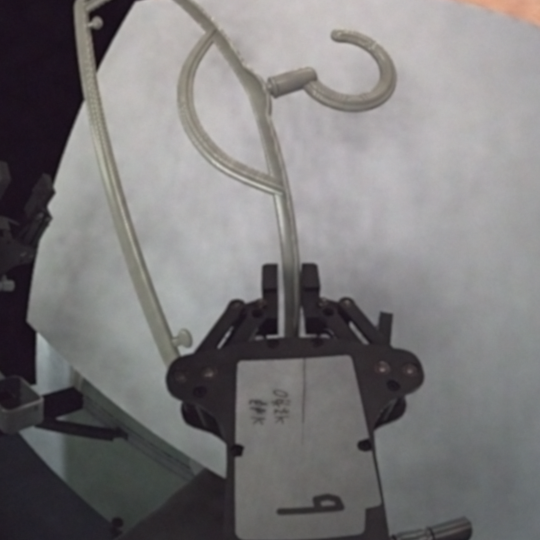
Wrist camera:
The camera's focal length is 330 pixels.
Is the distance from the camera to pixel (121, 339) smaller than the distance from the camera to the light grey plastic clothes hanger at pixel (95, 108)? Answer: No.
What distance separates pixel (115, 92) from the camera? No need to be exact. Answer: 0.33 meters.
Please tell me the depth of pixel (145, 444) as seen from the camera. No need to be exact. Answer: 1.11 meters.
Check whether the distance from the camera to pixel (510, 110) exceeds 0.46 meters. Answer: No.
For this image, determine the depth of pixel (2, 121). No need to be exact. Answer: 0.80 meters.
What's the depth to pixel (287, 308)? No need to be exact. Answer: 0.17 meters.
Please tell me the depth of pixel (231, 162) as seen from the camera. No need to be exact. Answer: 0.17 meters.
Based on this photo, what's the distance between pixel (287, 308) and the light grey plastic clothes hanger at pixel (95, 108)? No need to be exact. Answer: 0.16 meters.
